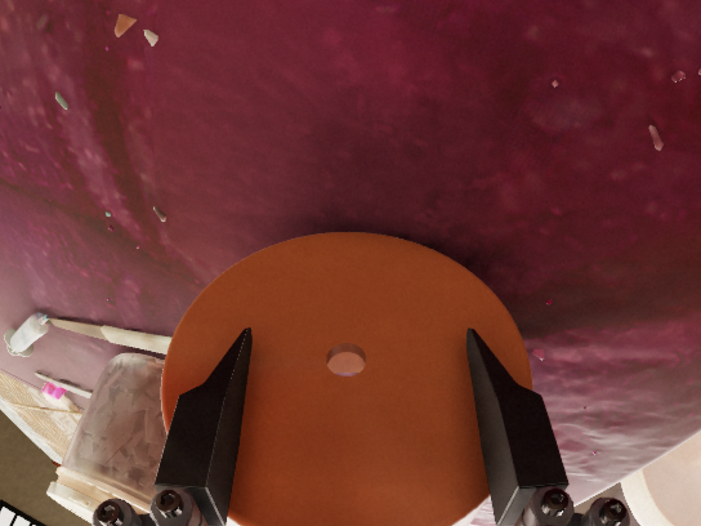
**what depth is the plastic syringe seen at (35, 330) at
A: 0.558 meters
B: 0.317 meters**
B

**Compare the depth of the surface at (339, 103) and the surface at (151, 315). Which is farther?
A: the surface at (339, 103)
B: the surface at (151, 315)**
B

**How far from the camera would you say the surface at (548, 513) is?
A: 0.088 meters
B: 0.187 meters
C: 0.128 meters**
A

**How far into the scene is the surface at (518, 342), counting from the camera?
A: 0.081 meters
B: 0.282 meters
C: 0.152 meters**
C

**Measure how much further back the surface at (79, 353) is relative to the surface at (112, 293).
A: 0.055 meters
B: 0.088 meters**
B

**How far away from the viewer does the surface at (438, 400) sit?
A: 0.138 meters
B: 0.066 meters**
A

